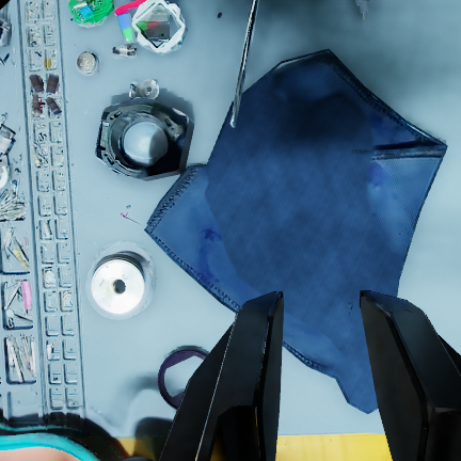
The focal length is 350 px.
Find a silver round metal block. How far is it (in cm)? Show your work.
Location: (115, 304)
Opposite edges: (89, 300), (151, 270)
Span in the image = √((151 − 89)² + (300 − 270)²) = 69 px
True span ≈ 3.5 cm
Depth = focal length × true span ÷ span in the image = 350 × 3.5 ÷ 69 = 17.8 cm
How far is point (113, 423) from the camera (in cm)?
19.3
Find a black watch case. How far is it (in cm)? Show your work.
Location: (164, 136)
Opposite edges: (99, 129), (189, 148)
Span in the image = √((189 − 99)² + (148 − 129)²) = 92 px
True span ≈ 4.7 cm
Depth = focal length × true span ÷ span in the image = 350 × 4.7 ÷ 92 = 17.9 cm
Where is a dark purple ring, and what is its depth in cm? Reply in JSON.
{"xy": [161, 385], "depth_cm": 18.9}
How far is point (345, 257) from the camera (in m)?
0.182
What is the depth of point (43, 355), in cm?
19.2
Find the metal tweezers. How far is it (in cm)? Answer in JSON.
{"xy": [234, 117], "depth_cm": 14.0}
